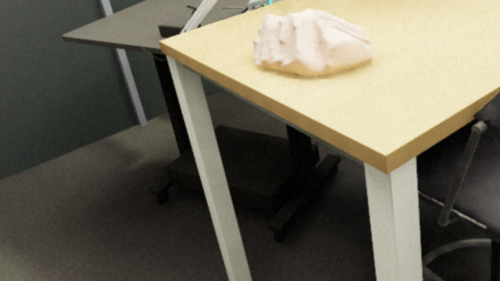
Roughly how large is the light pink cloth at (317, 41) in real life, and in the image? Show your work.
Real size ≈ 27.6 cm
Edge pixels: (253, 45), (368, 38)
Size in pixels = √((368 - 253)² + (45 - 38)²) = 115 px
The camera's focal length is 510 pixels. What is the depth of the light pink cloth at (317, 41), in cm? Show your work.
Distance from the camera = focal length × real size / size in pixels = 510 × 27.6 / 115 = 122.4 cm
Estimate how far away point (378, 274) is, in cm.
95.6
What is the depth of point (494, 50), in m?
1.091
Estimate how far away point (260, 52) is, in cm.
117.6
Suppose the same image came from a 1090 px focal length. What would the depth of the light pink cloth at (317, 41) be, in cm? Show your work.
Distance from the camera = focal length × real size / size in pixels = 1090 × 27.6 / 115 = 261.6 cm
